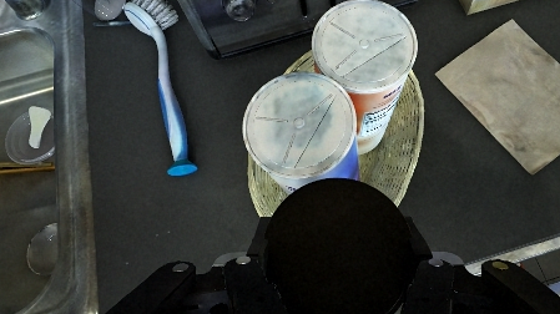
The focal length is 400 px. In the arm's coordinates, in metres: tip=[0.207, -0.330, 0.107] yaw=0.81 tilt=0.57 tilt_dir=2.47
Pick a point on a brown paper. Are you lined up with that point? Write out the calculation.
Brown paper: at (531, 85)
Spot straight below the gripper: (337, 238)
Offset right in the image ≈ 0.225 m
Offset up in the image ≈ 0.192 m
Image right, in the arm's axes = (cos(yaw), sin(yaw)) = (cos(0.81), sin(0.81)) = (0.689, 0.724)
Image up, in the arm's axes = (-sin(yaw), cos(yaw)) = (-0.724, 0.689)
Move = offset right × image right + offset up × image up = 0.225 × (0.689, 0.724) + 0.192 × (-0.724, 0.689) = (0.016, 0.295) m
Target = tip + move = (0.207, -0.330) + (0.016, 0.295) = (0.223, -0.035) m
Distance to move = √(0.016² + 0.295²) = 0.295 m
Lined up (within 0.02 m)? 0.295 ≥ 0.02, so no
